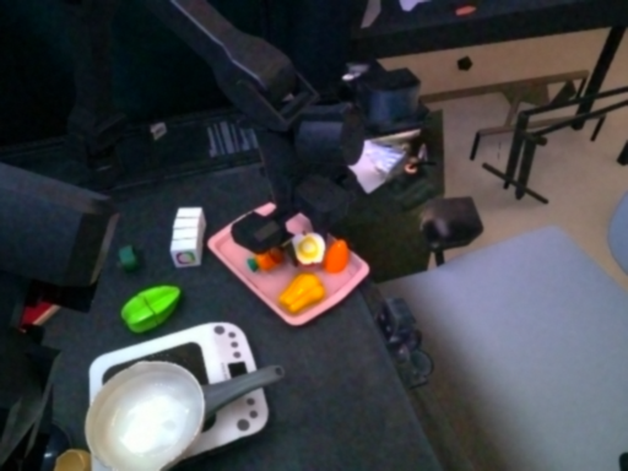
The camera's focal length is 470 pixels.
Looking through the camera, the white pan near (150, 416) is about 50 cm away.
Weighing the spot at (404, 329) against the orange toy food near (333, 256) for camera distance, the nearer is the spot at (404, 329).
The white toy sushi roll slice near (180, 254) appears at a camera distance of 68 cm.
The camera is separated from the spot at (272, 341) by 60 cm.
The Euclidean distance from the bell pepper near (312, 292) to the white toy sushi roll slice near (180, 254) measures 20 cm.
The spot at (88, 126) has a depth from the camera of 71 cm.
The photo places the bell pepper near (312, 292) at a depth of 63 cm.
The range from the camera to the green toy food near (135, 308) is 59 cm.
